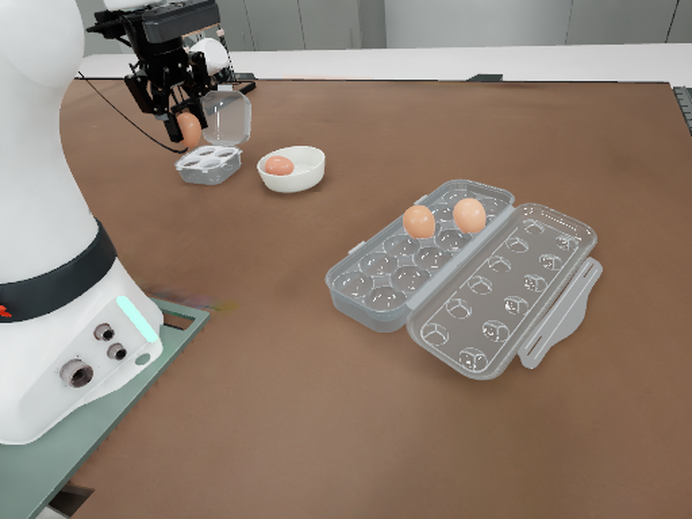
Prompt: Checking: how far is the white bowl near (304, 157) from my camera right now?
Response: Around 82.8 cm.

Prompt: What's the depth to the brown egg near (192, 122)?
Response: Around 73.3 cm.

Prompt: Tell me: the spot at (298, 379) or the spot at (191, 289), which is nearer the camera?
Response: The spot at (298, 379).

Prompt: depth from camera for the spot at (554, 199)
Response: Around 65.8 cm.

Prompt: Please report the distance between the lens and the spot at (69, 3).
Response: Around 30.7 cm.

Prompt: Depth-wise, the spot at (654, 500) or the spot at (216, 315): which comes first?
Response: The spot at (654, 500).

Prompt: Say the depth of the spot at (656, 218).
Response: Around 59.4 cm.

